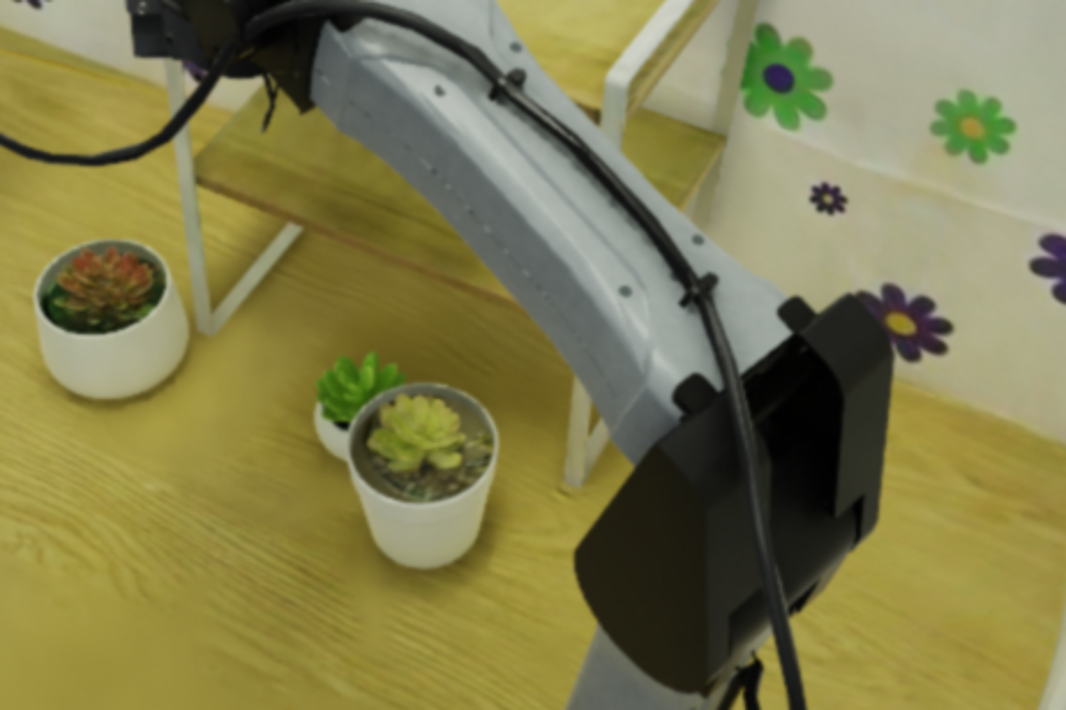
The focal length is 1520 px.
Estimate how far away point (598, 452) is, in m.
1.020
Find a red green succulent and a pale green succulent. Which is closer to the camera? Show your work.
Red green succulent: at (95, 312), depth: about 101.4 cm
Pale green succulent: at (448, 469), depth: about 89.8 cm
Compare the depths: 89.8 < 101.4
Closer to the camera: pale green succulent
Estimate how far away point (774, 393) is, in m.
0.492
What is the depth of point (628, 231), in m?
0.485
